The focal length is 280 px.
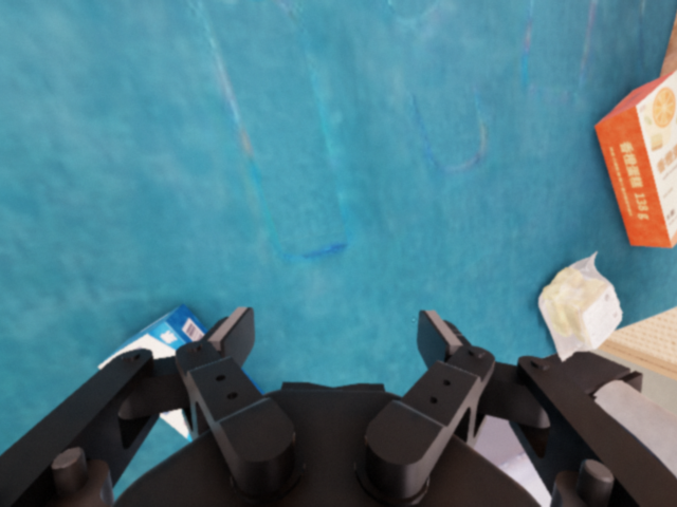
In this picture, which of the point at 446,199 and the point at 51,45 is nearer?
the point at 51,45

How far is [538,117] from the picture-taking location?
359mm

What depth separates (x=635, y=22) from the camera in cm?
38.4

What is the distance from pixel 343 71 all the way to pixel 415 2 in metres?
0.11

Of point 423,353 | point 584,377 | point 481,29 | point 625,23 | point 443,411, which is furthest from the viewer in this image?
point 584,377

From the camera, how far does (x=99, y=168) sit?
228 mm

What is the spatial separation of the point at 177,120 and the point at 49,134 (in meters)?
0.09

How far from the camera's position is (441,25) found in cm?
30.0

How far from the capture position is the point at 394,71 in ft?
0.96

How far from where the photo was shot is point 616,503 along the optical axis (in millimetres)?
56

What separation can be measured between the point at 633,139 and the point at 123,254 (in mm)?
595

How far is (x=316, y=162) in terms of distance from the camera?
0.924 feet

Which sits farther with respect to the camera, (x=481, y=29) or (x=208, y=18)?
(x=481, y=29)

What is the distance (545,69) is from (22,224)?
557 millimetres

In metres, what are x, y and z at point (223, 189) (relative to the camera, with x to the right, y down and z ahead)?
(-0.106, -0.059, 0.259)

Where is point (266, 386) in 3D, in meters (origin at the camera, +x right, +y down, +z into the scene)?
(-0.078, 0.143, 0.303)

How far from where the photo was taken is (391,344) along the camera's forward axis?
0.35 meters

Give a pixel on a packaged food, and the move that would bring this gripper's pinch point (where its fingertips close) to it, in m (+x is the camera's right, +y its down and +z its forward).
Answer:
(571,323), offset (0.317, 0.059, 0.232)
